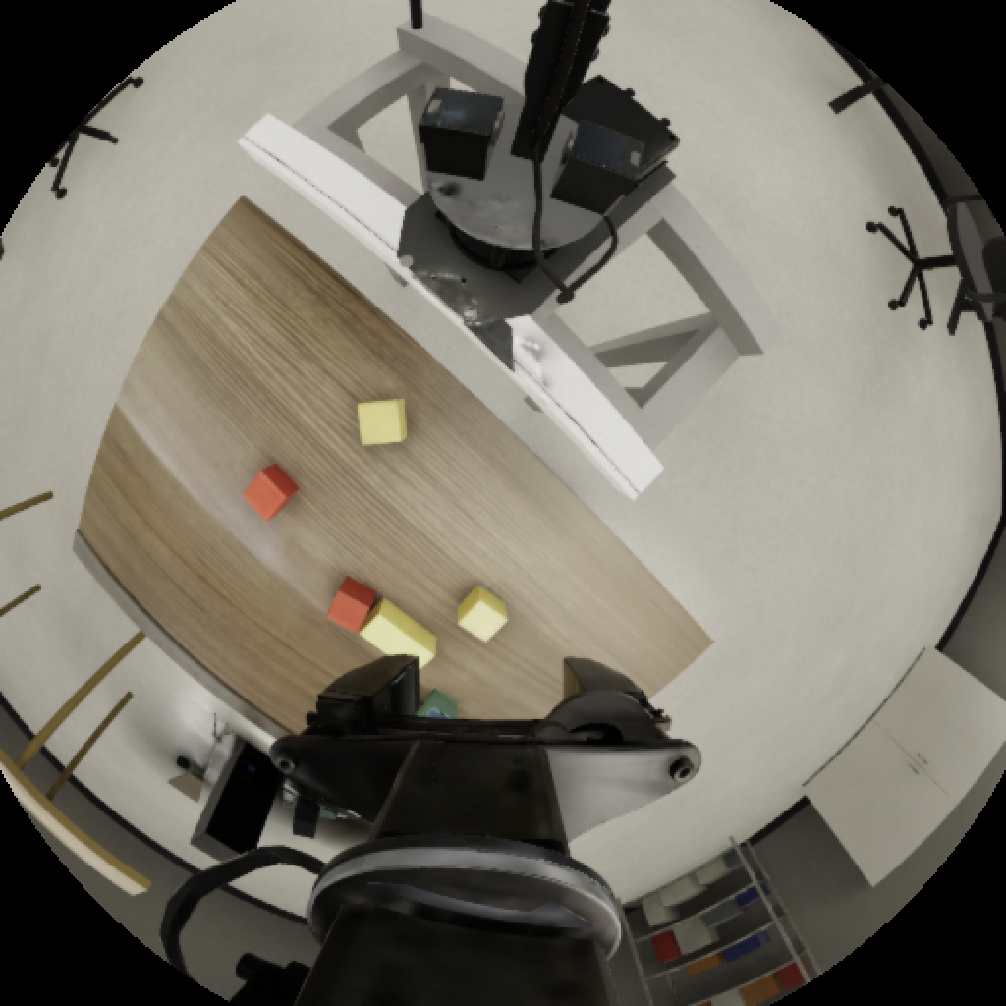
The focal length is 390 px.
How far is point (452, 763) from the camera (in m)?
0.06
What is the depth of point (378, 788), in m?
0.07
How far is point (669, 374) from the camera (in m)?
0.35
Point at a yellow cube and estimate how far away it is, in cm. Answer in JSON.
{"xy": [486, 614], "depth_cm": 29.7}
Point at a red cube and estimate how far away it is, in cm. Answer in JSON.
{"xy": [344, 602], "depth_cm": 28.3}
